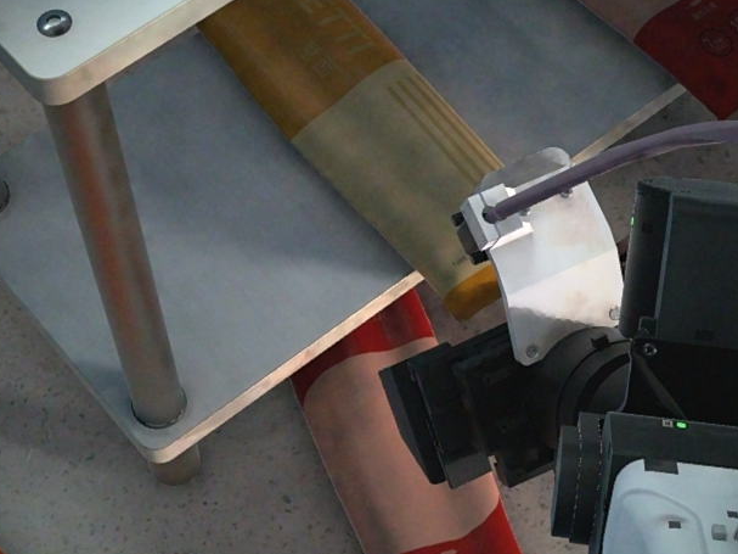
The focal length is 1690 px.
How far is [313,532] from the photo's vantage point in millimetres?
856

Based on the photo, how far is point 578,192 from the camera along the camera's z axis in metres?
0.700

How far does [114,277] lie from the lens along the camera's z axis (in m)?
0.700

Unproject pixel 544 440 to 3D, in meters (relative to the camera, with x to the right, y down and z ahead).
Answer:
(0.074, 0.068, 0.708)

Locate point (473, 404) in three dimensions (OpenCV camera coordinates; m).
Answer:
(0.043, 0.053, 0.697)

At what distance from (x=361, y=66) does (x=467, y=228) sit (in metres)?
0.232

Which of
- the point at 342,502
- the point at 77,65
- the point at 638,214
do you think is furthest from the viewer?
the point at 342,502

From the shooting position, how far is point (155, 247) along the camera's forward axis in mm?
871

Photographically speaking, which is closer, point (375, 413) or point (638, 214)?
point (638, 214)

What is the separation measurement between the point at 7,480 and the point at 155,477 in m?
0.077

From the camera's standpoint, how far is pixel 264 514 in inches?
33.93

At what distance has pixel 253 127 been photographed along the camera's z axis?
91.1 cm

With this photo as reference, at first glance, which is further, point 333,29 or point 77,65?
point 333,29

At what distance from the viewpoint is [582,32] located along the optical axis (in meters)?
0.942

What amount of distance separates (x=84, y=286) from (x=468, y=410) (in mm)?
249

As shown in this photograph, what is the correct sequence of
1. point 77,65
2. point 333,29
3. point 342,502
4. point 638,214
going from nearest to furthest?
point 77,65, point 638,214, point 342,502, point 333,29

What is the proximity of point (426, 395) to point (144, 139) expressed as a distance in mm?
277

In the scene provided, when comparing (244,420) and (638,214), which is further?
(244,420)

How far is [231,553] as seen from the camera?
0.851 metres

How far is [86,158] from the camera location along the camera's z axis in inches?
24.79

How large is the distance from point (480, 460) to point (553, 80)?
273mm

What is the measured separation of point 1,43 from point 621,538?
267mm

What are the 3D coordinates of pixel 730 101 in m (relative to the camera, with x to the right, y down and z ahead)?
(0.192, -0.093, 0.895)
